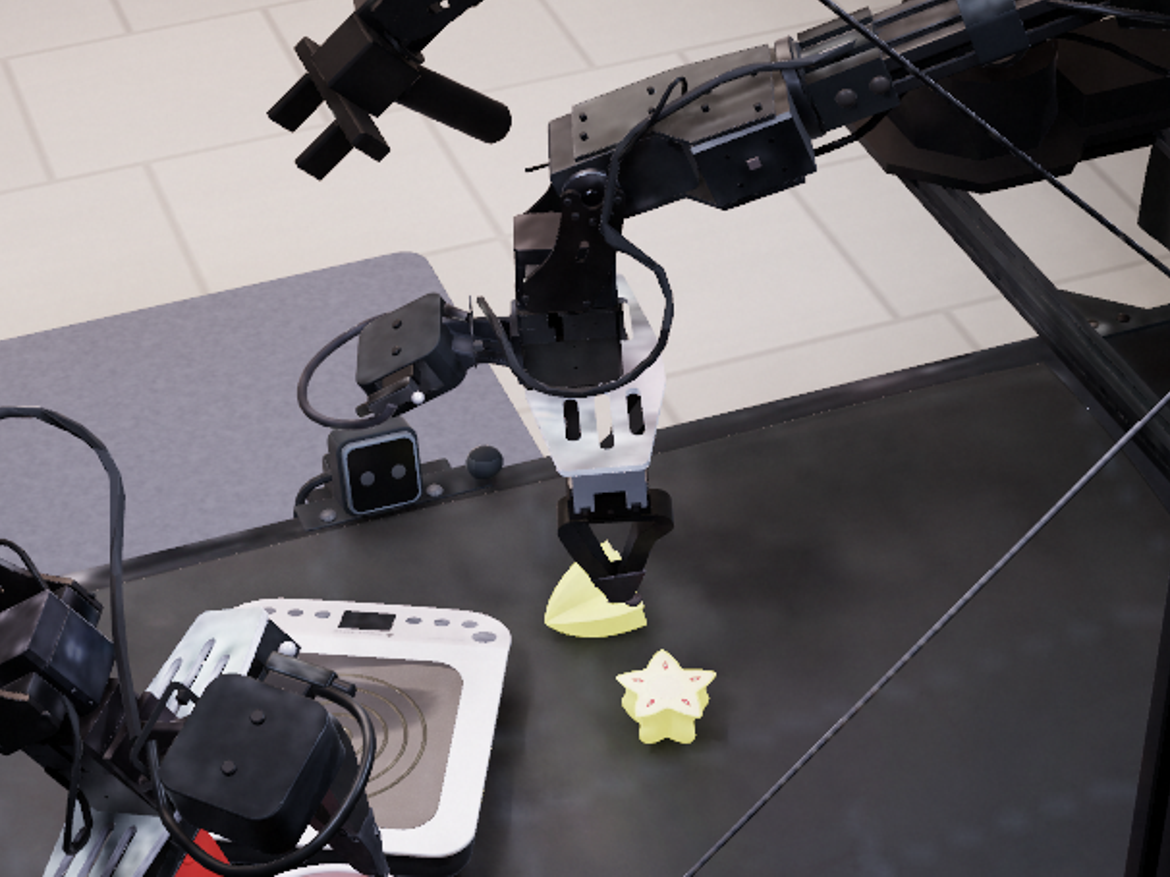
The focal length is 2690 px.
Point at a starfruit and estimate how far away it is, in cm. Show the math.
Position in the image: (670, 704)
Edges: (643, 741), (673, 658)
Span in the image = sqrt((673 - 643)^2 + (741 - 658)^2) = 88 px
True span ≈ 4.6 cm
Distance = focal length * true span / span in the image = 2690 * 4.6 / 88 = 140.6 cm
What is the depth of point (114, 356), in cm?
291.5
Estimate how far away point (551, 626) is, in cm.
141.1
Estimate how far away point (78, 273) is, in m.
3.053
